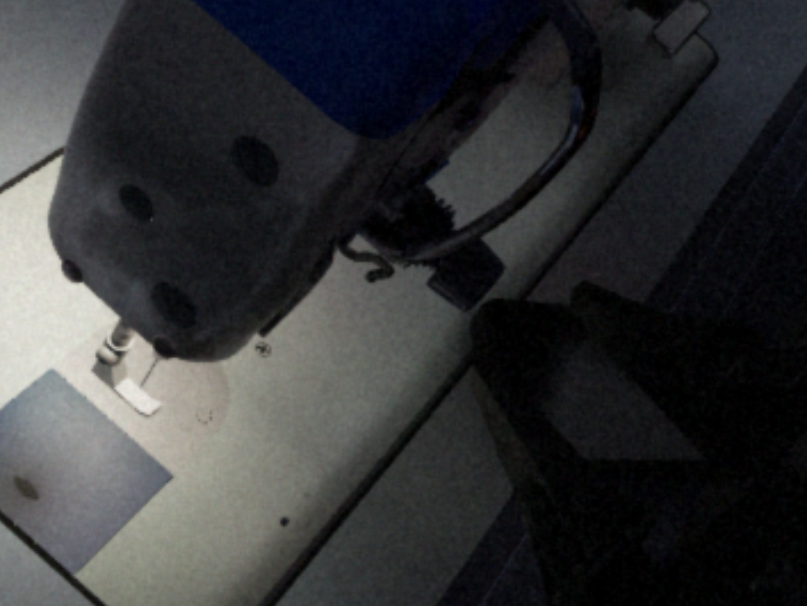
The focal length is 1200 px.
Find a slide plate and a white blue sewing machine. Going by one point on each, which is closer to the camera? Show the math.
Slide plate: pixel (23, 465), depth ≈ 38.9 cm
White blue sewing machine: pixel (404, 30), depth ≈ 25.1 cm
Comparison: 25.1 < 38.9
Answer: white blue sewing machine
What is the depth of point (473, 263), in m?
0.36
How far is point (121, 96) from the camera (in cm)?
29.9
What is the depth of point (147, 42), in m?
0.28
